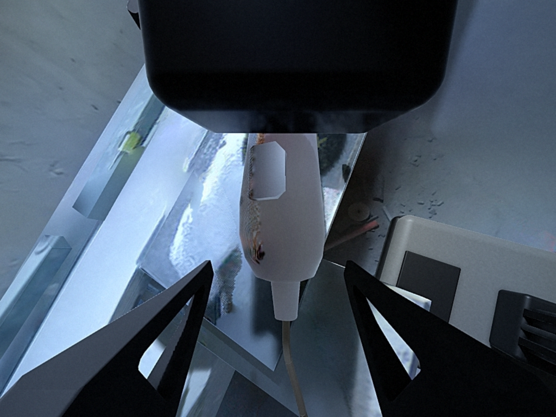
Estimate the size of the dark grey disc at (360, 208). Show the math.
Actual size ≈ 11.0 cm
Endpoints: (360, 201), (360, 223)
Size in the image = 223 - 201 = 22 px
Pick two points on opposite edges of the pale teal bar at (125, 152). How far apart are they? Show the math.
Actual size ≈ 5.4 cm
Endpoints: (109, 143), (137, 160)
Size in the image = sqrt((137 - 109)^2 + (160 - 143)^2) = 33 px
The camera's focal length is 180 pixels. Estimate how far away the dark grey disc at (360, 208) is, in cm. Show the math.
Distance from the camera = focal length * actual size / size in the image = 180 * 11.0 / 22 = 90.0 cm
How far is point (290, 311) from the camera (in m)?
0.124
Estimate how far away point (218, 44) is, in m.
0.022
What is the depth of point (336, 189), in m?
0.174
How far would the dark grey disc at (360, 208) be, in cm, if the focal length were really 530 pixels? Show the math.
Distance from the camera = focal length * actual size / size in the image = 530 * 11.0 / 22 = 265.0 cm
